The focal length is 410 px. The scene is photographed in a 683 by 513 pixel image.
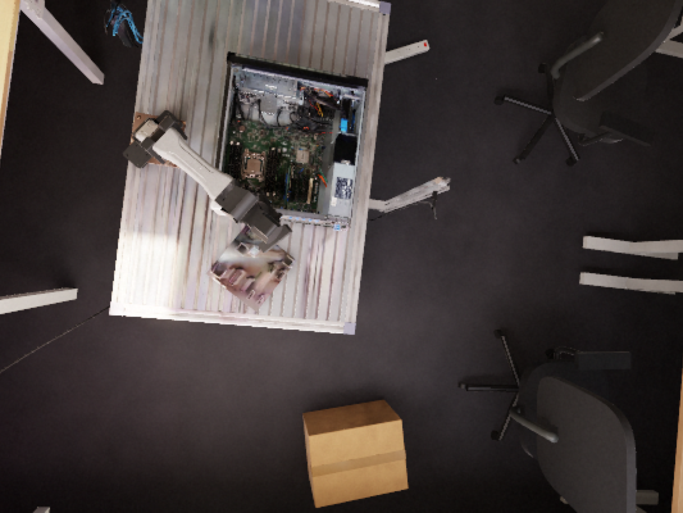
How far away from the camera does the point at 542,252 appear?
248.6 cm

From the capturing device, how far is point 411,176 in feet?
7.678

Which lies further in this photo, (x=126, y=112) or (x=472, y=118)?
(x=472, y=118)

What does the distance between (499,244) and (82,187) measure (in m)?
2.279

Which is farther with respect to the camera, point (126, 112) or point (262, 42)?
point (126, 112)

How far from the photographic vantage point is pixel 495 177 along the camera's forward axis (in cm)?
243.7

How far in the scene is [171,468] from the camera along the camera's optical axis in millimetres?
2072

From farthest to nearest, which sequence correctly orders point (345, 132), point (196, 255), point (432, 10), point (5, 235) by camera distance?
point (432, 10), point (5, 235), point (196, 255), point (345, 132)

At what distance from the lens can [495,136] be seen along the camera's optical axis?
2.442m

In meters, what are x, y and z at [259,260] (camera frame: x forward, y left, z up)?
(1.374, 0.276, -0.015)

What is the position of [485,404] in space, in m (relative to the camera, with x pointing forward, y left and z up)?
(2.397, -0.844, -0.870)

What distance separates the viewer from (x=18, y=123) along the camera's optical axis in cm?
197.4

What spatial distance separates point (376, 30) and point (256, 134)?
1.893 ft

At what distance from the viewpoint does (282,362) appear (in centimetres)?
218.5

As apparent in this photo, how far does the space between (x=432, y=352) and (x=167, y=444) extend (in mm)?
1491

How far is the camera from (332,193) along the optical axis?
4.095ft

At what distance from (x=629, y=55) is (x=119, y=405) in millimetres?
2690
